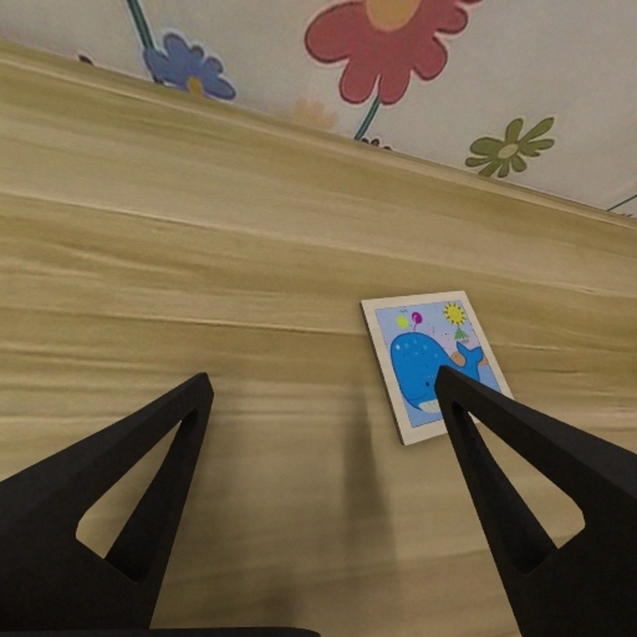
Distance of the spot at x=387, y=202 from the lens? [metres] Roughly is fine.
0.27 metres.
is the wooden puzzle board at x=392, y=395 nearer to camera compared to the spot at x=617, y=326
Yep.
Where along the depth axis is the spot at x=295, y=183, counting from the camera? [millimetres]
244 millimetres.
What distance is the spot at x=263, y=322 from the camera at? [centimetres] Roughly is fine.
18 centimetres.
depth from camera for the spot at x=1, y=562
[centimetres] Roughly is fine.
4 centimetres.
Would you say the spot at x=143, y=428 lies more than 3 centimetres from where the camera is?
Yep.
